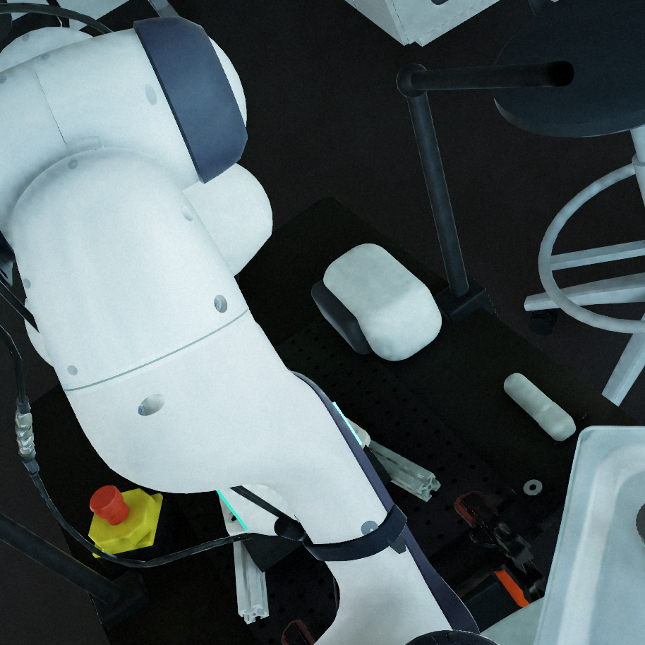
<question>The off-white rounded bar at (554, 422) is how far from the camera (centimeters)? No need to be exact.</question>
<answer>approximately 110 cm</answer>
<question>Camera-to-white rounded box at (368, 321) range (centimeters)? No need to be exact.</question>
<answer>approximately 126 cm</answer>
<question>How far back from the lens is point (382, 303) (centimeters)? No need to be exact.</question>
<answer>approximately 126 cm</answer>
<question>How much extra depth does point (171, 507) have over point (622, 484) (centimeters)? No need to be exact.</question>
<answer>approximately 41 cm</answer>
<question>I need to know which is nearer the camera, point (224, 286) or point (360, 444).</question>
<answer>point (224, 286)</answer>
